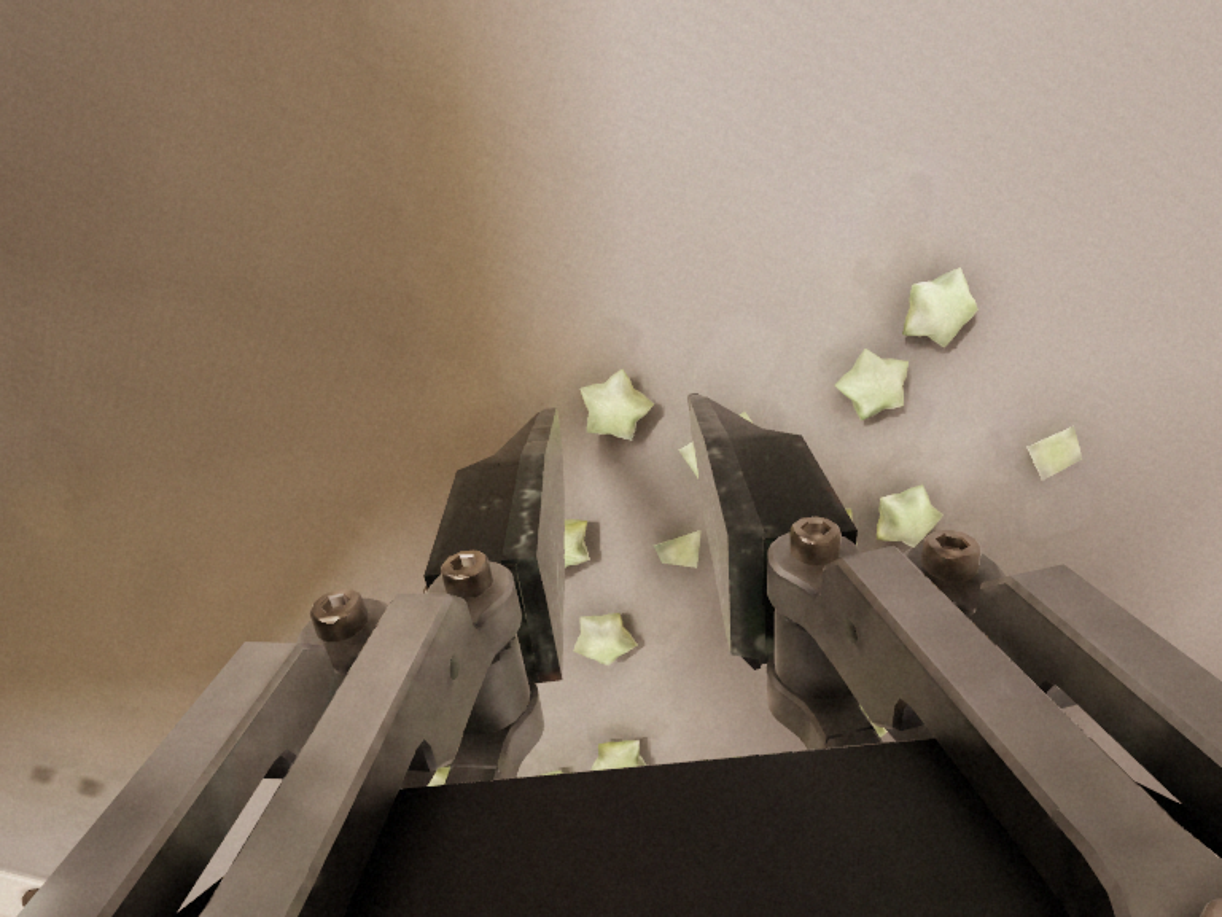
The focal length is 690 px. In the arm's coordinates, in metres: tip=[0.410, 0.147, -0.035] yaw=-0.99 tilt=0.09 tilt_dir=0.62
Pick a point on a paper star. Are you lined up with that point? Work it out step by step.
Paper star: at (614, 405)
Going straight down, the gripper lands at: (621, 404)
Offset right in the picture ≈ -0.001 m
Offset up in the picture ≈ 0.000 m
Picture right, in the arm's axes = (cos(yaw), sin(yaw)) = (cos(-0.99), sin(-0.99)) = (0.549, -0.836)
Picture up, in the arm's axes = (-sin(yaw), cos(yaw)) = (0.836, 0.549)
Move = offset right × picture right + offset up × picture up = -0.001 × (0.549, -0.836) + 0.000 × (0.836, 0.549) = (-0.001, 0.001) m
New position = tip + move = (0.410, 0.147) + (-0.001, 0.001) = (0.409, 0.148) m
Distance to move = √((-0.001)² + 0.001²) = 0.001 m
Lined up (within 0.02 m)? 0.001 < 0.02, so yes
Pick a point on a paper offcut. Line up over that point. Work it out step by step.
Paper offcut: at (665, 550)
Going straight down, the gripper lands at: (621, 404)
Offset right in the picture ≈ 0.007 m
Offset up in the picture ≈ -0.040 m
Picture right, in the arm's axes = (cos(yaw), sin(yaw)) = (cos(-0.99), sin(-0.99)) = (0.549, -0.836)
Picture up, in the arm's axes = (-sin(yaw), cos(yaw)) = (0.836, 0.549)
Move = offset right × picture right + offset up × picture up = 0.007 × (0.549, -0.836) + (-0.040) × (0.836, 0.549) = (-0.030, -0.028) m
New position = tip + move = (0.410, 0.147) + (-0.030, -0.028) = (0.380, 0.119) m
Distance to move = √((-0.030)² + (-0.028)²) = 0.041 m
Already lined up (within 0.02 m)? 0.041 ≥ 0.02, so no
